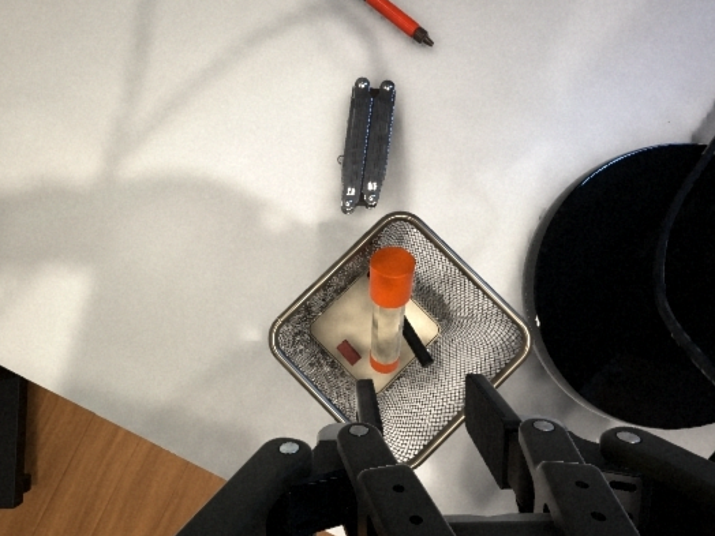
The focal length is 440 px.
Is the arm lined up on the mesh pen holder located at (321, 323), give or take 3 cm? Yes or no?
No.
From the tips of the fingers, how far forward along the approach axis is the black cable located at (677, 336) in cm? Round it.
8 cm.
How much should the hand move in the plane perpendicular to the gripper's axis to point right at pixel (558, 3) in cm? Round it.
14 cm to the right; 21 cm up.
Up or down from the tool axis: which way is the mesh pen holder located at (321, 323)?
Down.
